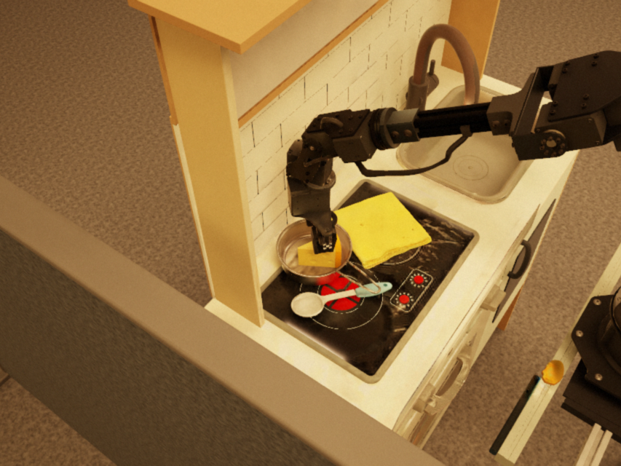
I'd like to know the distance between the silver pot @ (302, 274) and point (421, 438).
Answer:
43.2 cm
What's the depth of the spoon @ (314, 303) in this frame?
Answer:
81.8 cm
the depth at the yellow folded cloth @ (373, 223)?
Answer:
89.3 cm
I want to know how far the silver pot @ (302, 274) is from the camera.
Answer:
81.4 cm
checking depth order, point (143, 250) or point (255, 2) nearer the camera?
Answer:
point (255, 2)
Does point (552, 258) sit beyond the 300 cm mark from the camera? Write 1 for yes and 0 for no.
Answer:
0
